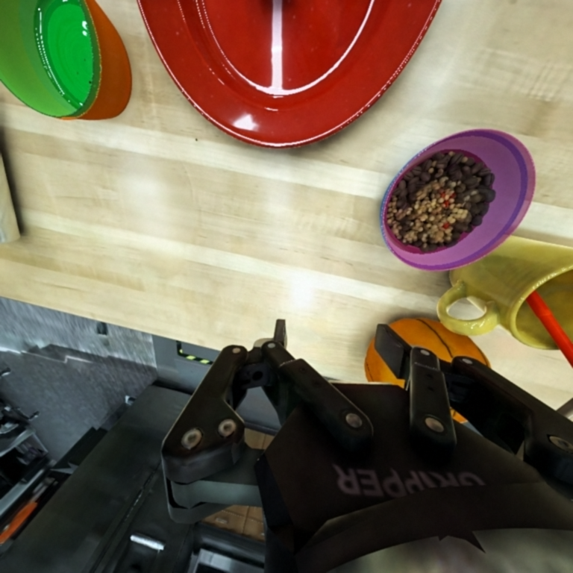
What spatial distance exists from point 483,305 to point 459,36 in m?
0.24

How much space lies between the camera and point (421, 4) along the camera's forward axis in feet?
0.51

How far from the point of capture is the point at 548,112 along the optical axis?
0.19 metres

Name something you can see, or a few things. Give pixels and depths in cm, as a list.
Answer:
- orange bowl (109,47): 18.5 cm

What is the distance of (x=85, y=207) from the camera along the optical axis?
0.30 metres

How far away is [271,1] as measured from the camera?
17.8cm

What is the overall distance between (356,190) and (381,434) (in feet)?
0.79

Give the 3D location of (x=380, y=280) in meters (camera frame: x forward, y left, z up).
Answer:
(0.280, -0.132, 0.009)

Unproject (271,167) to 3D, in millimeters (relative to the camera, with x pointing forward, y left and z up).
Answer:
(239, 18, 142)

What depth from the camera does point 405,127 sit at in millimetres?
206

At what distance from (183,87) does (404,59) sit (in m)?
0.20

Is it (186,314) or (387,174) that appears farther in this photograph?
(186,314)

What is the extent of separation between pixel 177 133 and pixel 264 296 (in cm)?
23.4

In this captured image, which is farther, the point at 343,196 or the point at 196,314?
the point at 196,314

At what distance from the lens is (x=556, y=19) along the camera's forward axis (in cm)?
16.3

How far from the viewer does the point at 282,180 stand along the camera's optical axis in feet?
0.80

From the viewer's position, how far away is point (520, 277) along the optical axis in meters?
0.17

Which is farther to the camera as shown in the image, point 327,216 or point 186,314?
point 186,314
